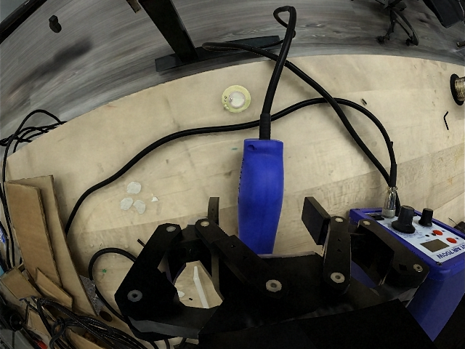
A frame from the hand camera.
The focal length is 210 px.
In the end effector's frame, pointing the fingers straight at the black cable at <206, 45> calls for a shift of 5.3 cm left and 16.3 cm up.
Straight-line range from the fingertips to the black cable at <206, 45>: 21.7 cm.
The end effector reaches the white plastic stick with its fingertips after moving 6.2 cm left, 11.3 cm down and 2.1 cm forward.
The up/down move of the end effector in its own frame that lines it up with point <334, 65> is 12.9 cm up.
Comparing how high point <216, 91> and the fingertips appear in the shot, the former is higher.
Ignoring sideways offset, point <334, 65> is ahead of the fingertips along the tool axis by 5.7 cm.
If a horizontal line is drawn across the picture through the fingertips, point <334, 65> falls above it.
